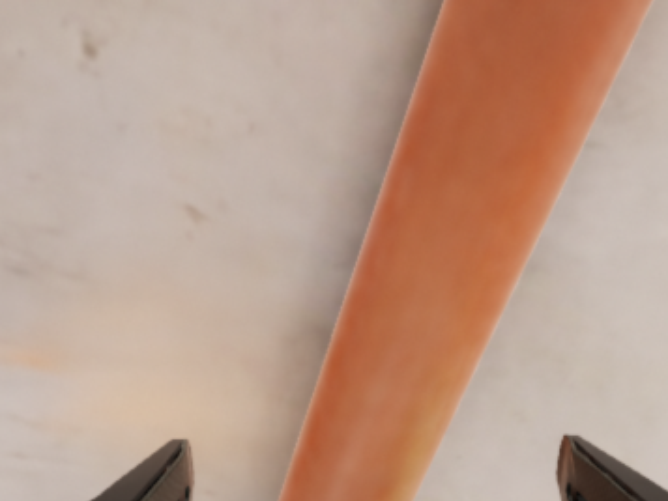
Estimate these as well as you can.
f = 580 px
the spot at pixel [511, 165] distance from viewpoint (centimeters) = 16.6
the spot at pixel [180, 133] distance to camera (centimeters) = 22.4
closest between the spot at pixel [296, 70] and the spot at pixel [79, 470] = spot at pixel [296, 70]
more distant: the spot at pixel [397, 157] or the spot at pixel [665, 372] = spot at pixel [665, 372]
